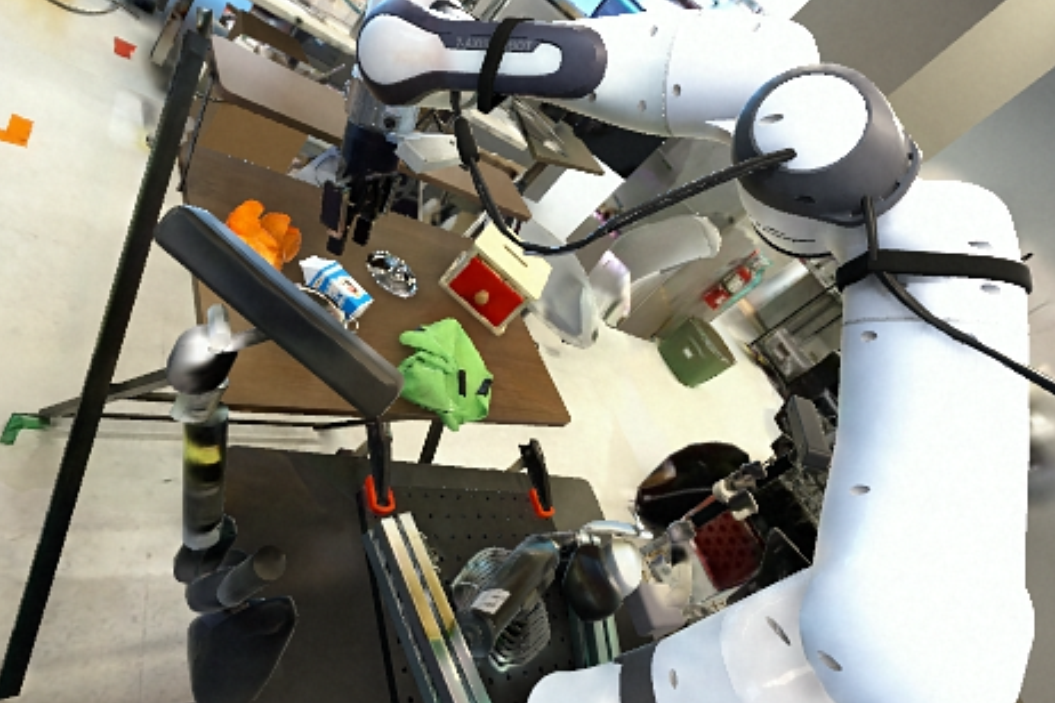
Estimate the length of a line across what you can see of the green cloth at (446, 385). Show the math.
Real span ≈ 15.9 cm
Opposite edges: (412, 331), (469, 422)
Span in the image = √((469 − 412)² + (422 − 331)²) = 107 px
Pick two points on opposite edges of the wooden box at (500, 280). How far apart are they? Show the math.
Real span ≈ 14.0 cm
Opposite edges: (467, 251), (527, 304)
Span in the image = √((527 − 467)² + (304 − 251)²) = 80 px
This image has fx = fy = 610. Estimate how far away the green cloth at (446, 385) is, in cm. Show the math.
Depth = focal length × real span / span in the image = 610 × 15.9 / 107 = 90.6 cm
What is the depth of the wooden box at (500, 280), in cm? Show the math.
Depth = focal length × real span / span in the image = 610 × 14.0 / 80 = 106.8 cm
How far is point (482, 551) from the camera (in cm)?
72.0
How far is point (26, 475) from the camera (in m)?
1.11
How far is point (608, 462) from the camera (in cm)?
244.5
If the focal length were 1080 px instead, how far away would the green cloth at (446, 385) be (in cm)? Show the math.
Depth = focal length × real span / span in the image = 1080 × 15.9 / 107 = 160.5 cm
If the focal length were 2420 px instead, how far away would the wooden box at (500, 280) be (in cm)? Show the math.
Depth = focal length × real span / span in the image = 2420 × 14.0 / 80 = 423.5 cm
